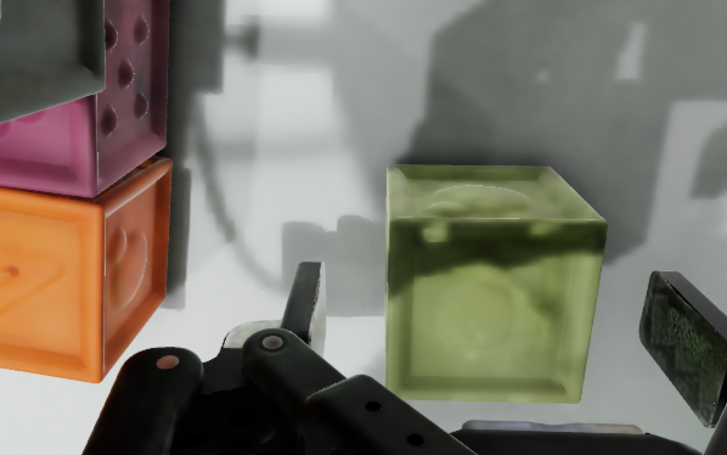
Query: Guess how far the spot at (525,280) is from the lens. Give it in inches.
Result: 6.0 inches
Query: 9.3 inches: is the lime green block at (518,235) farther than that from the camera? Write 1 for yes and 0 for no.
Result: 0
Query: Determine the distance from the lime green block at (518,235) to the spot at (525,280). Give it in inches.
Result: 0.5 inches
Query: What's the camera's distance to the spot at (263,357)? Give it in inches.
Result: 4.3 inches
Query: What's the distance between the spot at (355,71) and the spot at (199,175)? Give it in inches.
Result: 2.5 inches
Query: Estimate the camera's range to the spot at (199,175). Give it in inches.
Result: 7.9 inches
